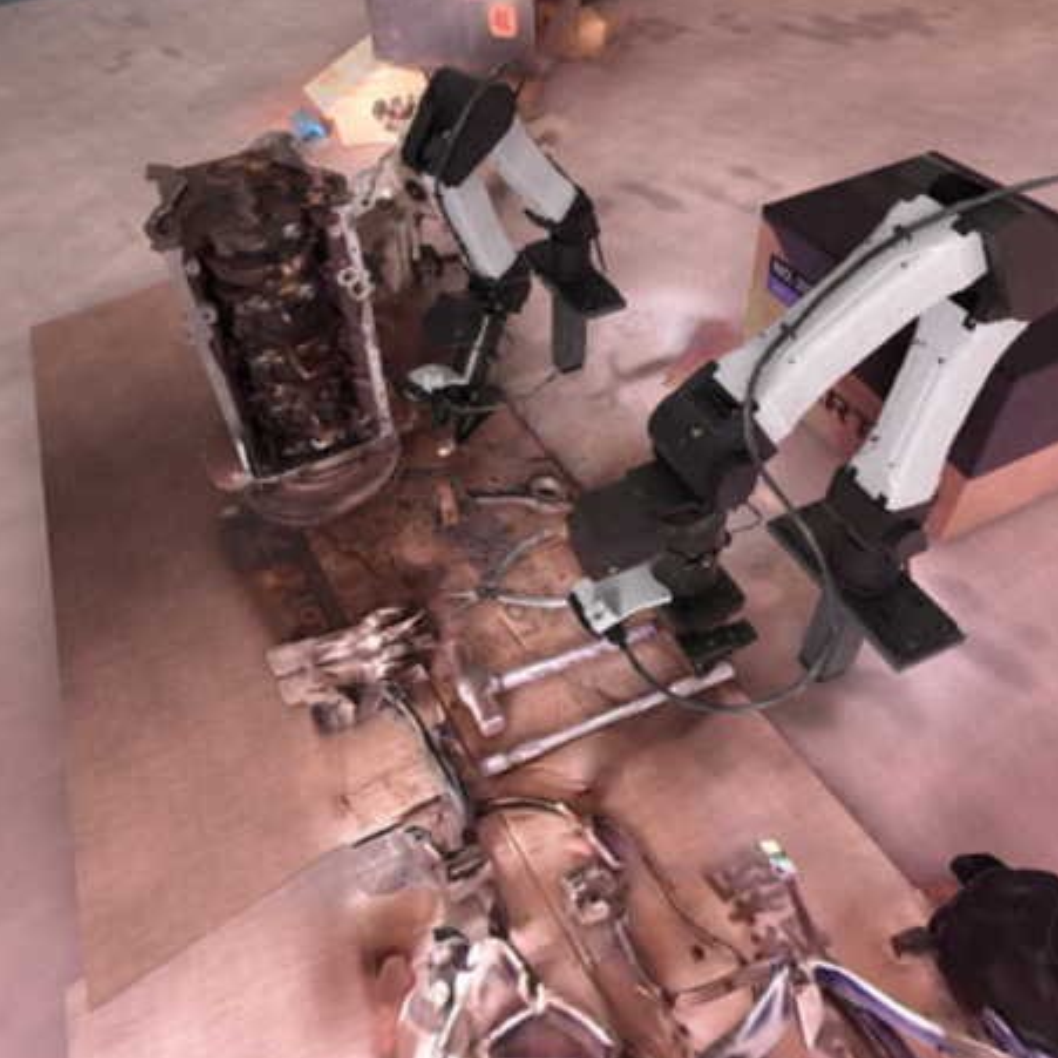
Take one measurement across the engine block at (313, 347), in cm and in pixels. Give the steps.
Actual size: about 50.2 cm
Endpoints: (265, 148), (354, 514)
Size in the image = sqrt((354 - 265)^2 + (514 - 148)^2) = 377 px
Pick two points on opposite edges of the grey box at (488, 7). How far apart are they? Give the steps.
Actual size: about 59.4 cm
Endpoints: (366, 1), (579, 13)
Size in the image = sqrt((579 - 366)^2 + (13 - 1)^2) = 213 px
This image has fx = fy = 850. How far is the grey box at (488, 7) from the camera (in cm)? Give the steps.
Distance = focal length * actual size / size in the image = 850 * 59.4 / 213 = 237.0 cm
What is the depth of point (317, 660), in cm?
104.4
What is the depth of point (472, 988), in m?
0.767
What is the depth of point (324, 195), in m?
1.027
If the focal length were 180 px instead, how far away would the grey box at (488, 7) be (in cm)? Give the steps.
Distance = focal length * actual size / size in the image = 180 * 59.4 / 213 = 50.2 cm
